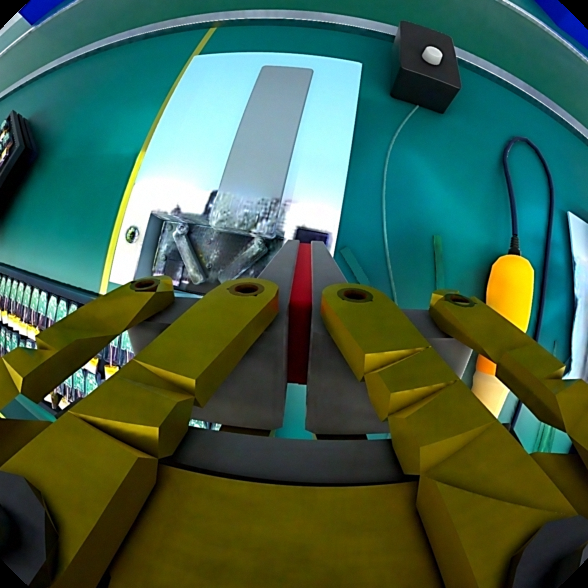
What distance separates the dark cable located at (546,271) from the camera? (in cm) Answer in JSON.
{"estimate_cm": 20.7}

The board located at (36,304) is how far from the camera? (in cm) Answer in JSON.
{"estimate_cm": 22.1}

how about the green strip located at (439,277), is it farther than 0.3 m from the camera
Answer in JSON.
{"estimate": false}

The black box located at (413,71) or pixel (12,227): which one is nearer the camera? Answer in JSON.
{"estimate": "black box located at (413,71)"}

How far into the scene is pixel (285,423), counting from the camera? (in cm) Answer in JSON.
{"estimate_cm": 22.2}

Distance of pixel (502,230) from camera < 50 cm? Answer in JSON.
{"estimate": true}

